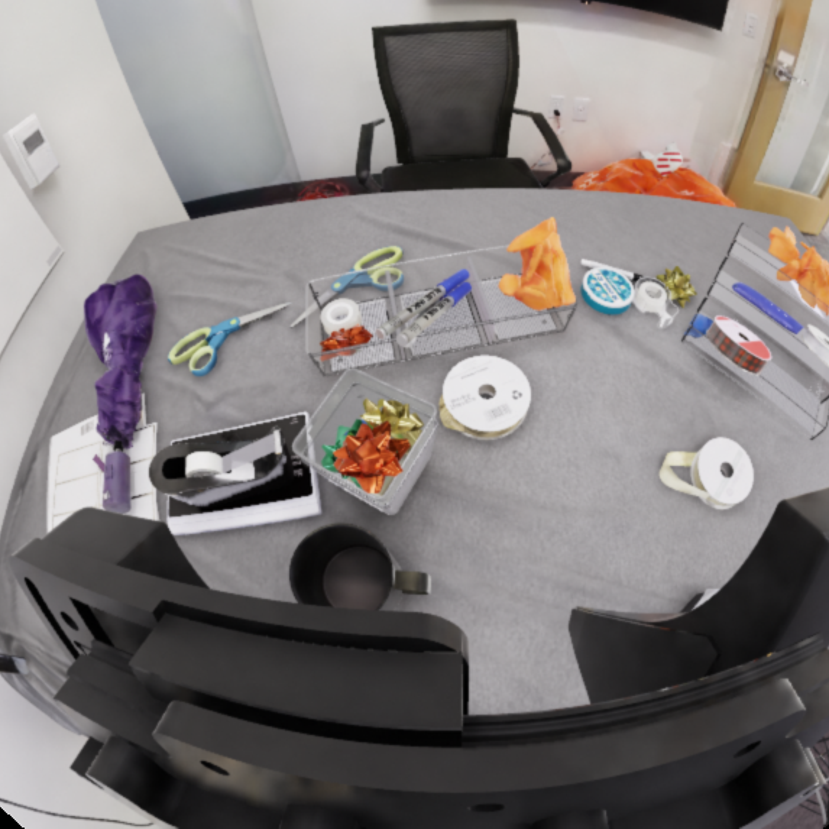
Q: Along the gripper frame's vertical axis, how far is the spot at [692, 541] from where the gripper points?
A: Down by 0.154 meters.
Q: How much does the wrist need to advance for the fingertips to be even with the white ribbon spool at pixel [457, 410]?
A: ~0.327 meters.
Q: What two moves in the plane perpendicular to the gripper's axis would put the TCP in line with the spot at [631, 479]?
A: Right by 0.193 meters; down by 0.103 meters.
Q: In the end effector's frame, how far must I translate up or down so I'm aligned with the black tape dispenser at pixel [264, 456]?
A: Down by 0.066 meters.
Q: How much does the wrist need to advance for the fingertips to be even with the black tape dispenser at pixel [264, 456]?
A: ~0.245 meters.
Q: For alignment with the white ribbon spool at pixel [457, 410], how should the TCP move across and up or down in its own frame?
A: Left by 0.003 meters; down by 0.038 meters.
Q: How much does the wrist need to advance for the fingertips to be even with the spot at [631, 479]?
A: ~0.282 meters.
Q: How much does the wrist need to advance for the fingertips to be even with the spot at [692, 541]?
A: ~0.222 meters.
